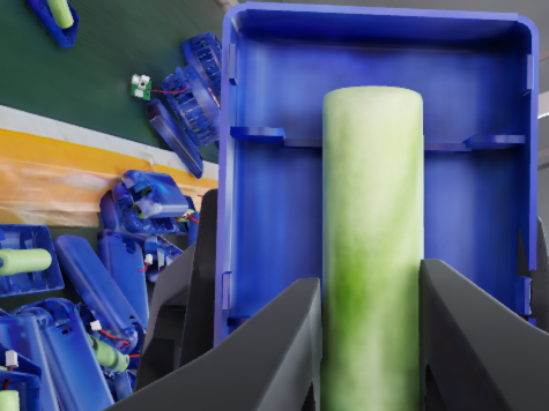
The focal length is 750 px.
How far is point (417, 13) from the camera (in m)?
0.101
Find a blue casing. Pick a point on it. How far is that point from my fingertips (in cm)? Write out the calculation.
Where the fingertips would meet: pixel (369, 307), depth ~ 10.3 cm
Blue casing: pixel (69, 256), depth ~ 49.7 cm
Ahead = object depth - fingertip depth = 49.7 - 10.3 = 39.4 cm
Right of the fingertips ~ -19.9 cm
Down from the fingertips ~ 1.9 cm
Distance = sqrt(ahead**2 + right**2 + down**2) = sqrt(39.4**2 + (-19.9)**2 + 1.9**2) = 44.2 cm
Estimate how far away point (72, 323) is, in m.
0.439
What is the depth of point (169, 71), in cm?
91.1
